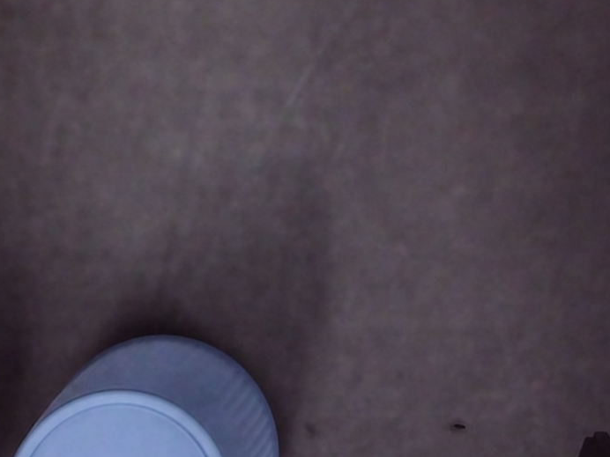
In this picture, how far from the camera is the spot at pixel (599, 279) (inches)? 13.8 inches
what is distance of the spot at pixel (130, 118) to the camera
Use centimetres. 34.8 centimetres
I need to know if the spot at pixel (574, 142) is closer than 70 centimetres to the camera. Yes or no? Yes
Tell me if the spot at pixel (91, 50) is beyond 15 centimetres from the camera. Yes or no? Yes
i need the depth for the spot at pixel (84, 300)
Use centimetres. 34.0 centimetres
